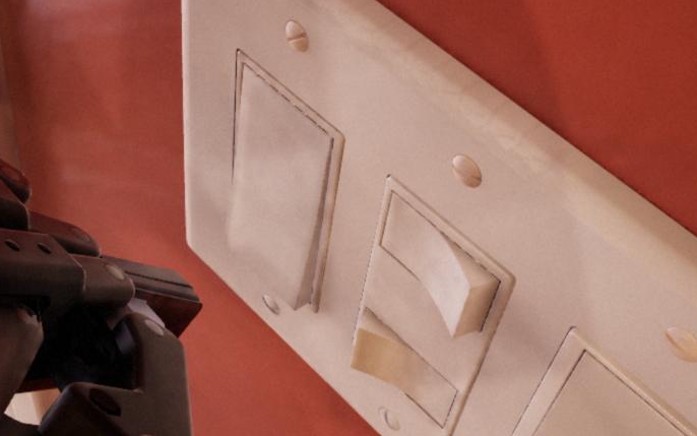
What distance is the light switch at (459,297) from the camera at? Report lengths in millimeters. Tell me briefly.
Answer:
Looks like 194 millimeters.
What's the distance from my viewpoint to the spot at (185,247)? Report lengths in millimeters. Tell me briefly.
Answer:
320 millimeters or so.
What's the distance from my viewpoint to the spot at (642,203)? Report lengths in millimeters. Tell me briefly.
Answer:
I'd estimate 163 millimeters.
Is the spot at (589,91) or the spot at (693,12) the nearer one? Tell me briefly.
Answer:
The spot at (693,12), I think.
